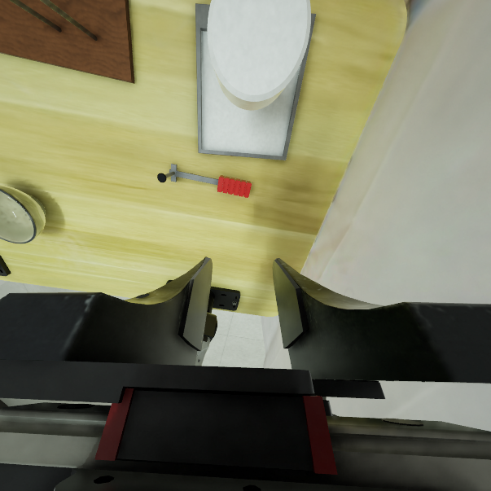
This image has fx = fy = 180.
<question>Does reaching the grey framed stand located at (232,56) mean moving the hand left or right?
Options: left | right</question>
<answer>left</answer>
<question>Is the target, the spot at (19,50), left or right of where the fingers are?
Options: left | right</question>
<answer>left</answer>
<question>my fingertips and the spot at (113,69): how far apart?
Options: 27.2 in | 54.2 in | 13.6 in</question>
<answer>13.6 in</answer>
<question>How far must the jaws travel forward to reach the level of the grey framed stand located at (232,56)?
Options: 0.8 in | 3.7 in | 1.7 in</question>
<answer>3.7 in</answer>
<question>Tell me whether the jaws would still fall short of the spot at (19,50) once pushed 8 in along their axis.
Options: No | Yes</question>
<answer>Yes</answer>
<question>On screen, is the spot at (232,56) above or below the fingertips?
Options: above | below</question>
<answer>above</answer>
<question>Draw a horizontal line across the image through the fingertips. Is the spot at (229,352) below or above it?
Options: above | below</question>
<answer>below</answer>
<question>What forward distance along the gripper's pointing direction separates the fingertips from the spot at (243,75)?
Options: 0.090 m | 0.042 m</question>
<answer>0.090 m</answer>
